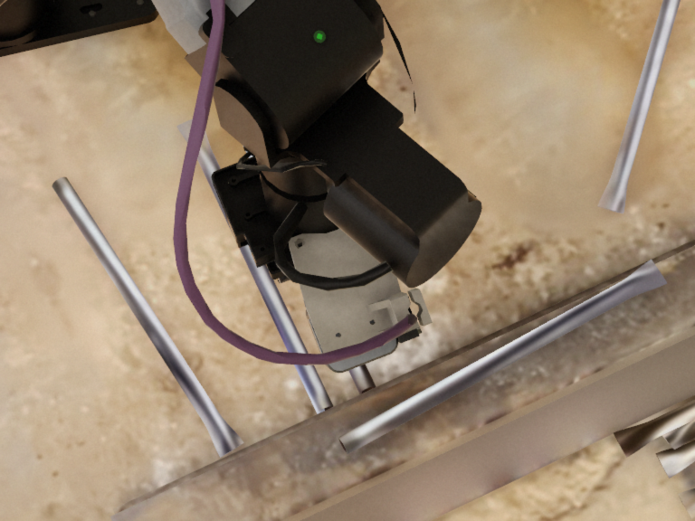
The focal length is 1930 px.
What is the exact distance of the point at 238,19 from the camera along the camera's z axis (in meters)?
0.896

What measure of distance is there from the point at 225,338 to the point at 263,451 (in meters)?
0.183

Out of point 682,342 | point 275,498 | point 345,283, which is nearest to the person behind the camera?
point 345,283

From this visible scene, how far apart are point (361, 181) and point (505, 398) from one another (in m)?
0.231

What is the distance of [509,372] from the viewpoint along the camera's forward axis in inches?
44.30

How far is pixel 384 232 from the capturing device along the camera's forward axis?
95.7 cm

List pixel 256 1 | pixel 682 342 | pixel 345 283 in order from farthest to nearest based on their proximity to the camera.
pixel 682 342
pixel 345 283
pixel 256 1

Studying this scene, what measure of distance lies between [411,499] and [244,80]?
1.227ft

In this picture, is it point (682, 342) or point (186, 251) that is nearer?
point (186, 251)

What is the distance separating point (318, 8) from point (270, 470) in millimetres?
313

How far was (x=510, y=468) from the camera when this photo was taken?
118.7cm

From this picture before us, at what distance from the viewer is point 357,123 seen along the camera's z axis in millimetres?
953

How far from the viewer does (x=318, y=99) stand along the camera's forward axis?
915mm

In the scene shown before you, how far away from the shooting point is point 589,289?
122.9 cm

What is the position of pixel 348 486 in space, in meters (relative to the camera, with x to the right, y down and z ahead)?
(0.001, 0.129, 1.104)

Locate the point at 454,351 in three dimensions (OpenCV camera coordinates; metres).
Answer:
(0.068, 0.057, 1.216)

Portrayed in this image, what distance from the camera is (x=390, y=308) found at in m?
1.041

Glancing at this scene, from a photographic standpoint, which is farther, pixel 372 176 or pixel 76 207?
pixel 76 207

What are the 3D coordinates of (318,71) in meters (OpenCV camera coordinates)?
(-0.013, -0.089, 0.909)

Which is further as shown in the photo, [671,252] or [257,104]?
[671,252]

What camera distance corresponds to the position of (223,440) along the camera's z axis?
3.929ft

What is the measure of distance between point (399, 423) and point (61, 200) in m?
0.295

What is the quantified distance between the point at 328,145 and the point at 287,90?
5.5 cm
